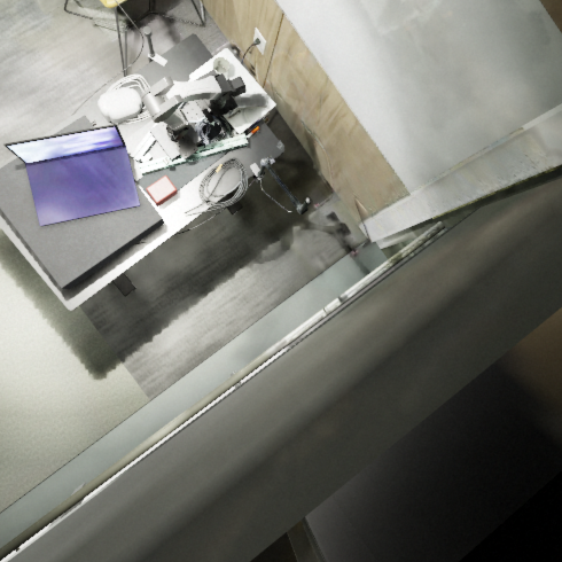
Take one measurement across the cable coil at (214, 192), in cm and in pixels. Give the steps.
Actual size ≈ 14.9 cm
Edge pixels: (205, 174), (223, 207)
Apparent size = √((223 − 205)² + (207 − 174)²) = 38 px
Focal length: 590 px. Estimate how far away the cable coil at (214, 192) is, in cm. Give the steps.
Depth = focal length × actual size / apparent size = 590 × 14.9 / 38 = 231.3 cm
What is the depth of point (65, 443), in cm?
303.6
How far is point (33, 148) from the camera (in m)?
1.968
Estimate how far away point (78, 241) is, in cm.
212.4
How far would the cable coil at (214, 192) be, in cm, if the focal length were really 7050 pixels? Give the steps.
Depth = focal length × actual size / apparent size = 7050 × 14.9 / 38 = 2764.3 cm
